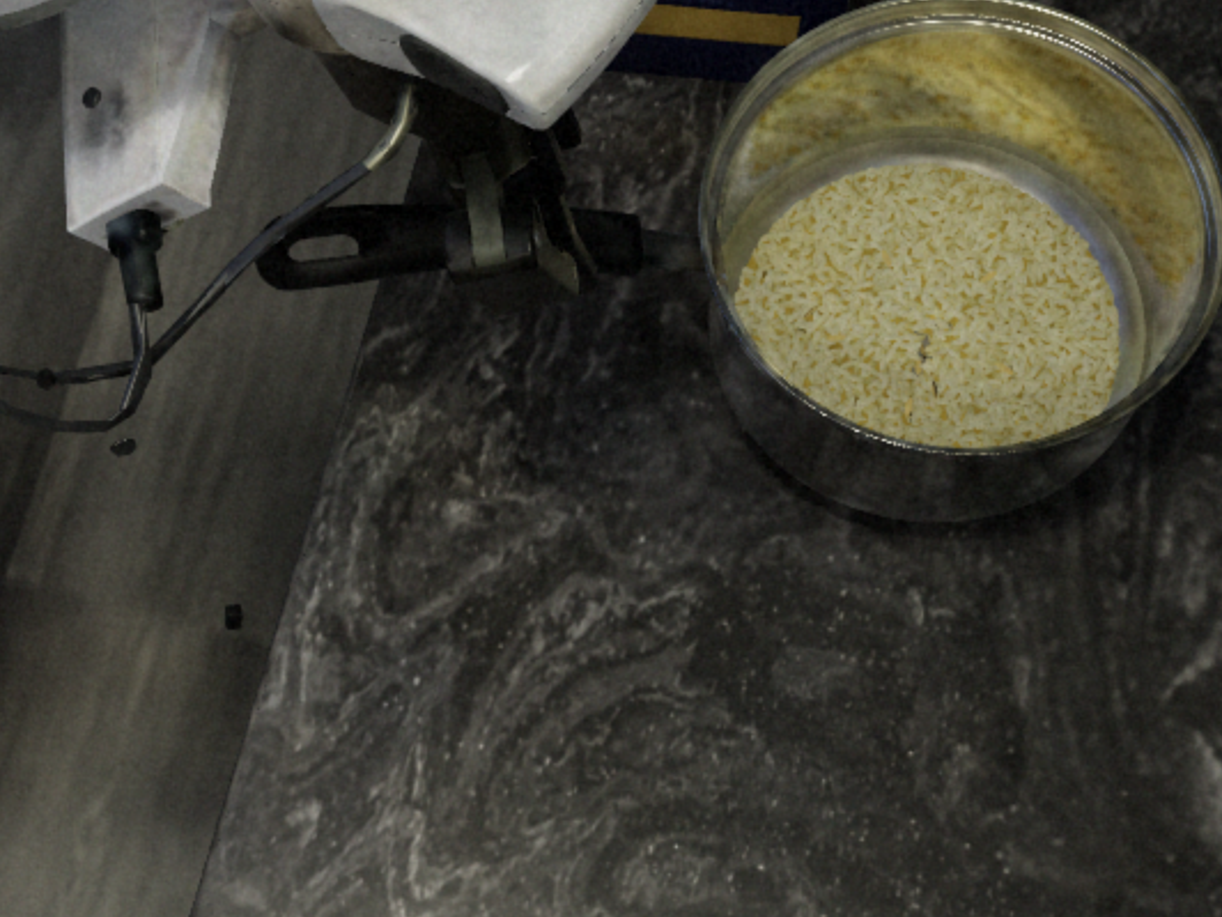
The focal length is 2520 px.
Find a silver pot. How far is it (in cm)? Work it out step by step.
Location: (1007, 90)
Endpoints: (732, 410), (1171, 82)
Apparent size = sqrt((1171 - 732)^2 + (410 - 82)^2) = 548 px
Real size: about 18.4 cm
Distance = focal length * real size / apparent size = 2520 * 18.4 / 548 = 84.6 cm
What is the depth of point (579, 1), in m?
0.625
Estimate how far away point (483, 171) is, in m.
0.733
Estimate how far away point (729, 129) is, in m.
0.874
